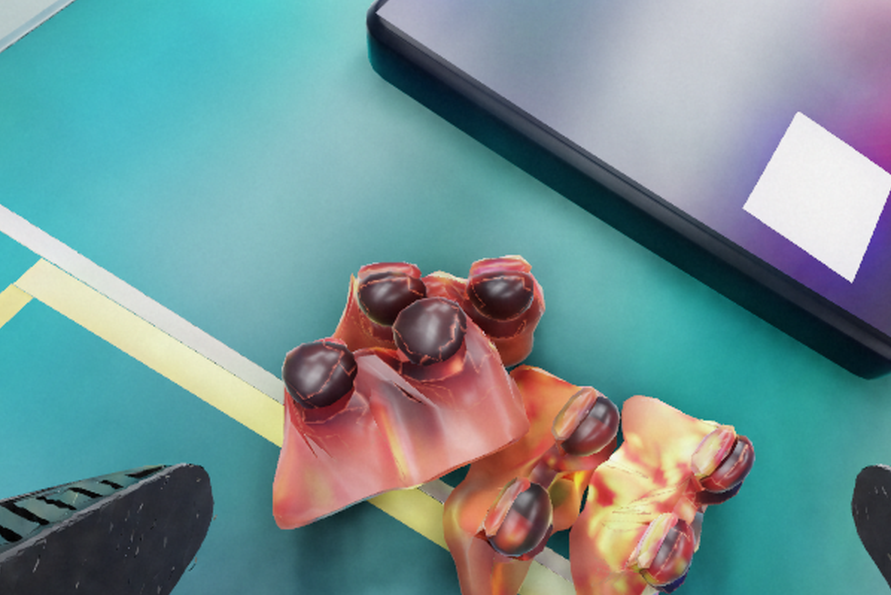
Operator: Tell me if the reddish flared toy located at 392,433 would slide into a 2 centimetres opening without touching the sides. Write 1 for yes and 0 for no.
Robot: 0
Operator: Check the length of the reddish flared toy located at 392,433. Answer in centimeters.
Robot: 6.4
